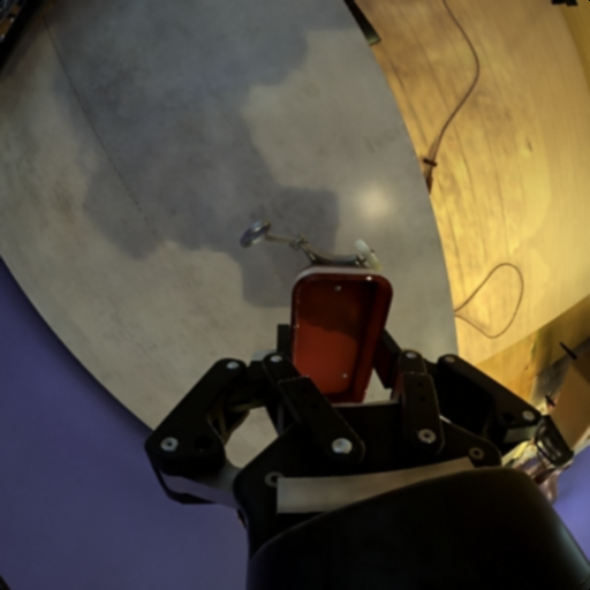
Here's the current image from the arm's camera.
**Question:** whats closer to the camera point <468, 172> or point <309, 58>
**Answer:** Point <309, 58>.

**Question:** Check: point <377, 452> nearer than 0.14 m to camera? (yes/no)
**Answer:** Yes.

**Question:** Give the depth of the red toy wagon at <353, 325> relative to the camera.
**Answer:** 0.160 m.

**Question:** Point <529, 278> closer than 0.66 m to the lens? (yes/no)
**Answer:** No.

**Question:** In this photo, does point <532, 212> lie less than 0.47 m from the point the shot was taken from? (yes/no)
**Answer:** No.

**Question:** Range to point <322, 0>?
**Answer:** 0.129 m.

**Question:** What's the range from the camera to point <199, 263>?
**Answer:** 0.238 m.

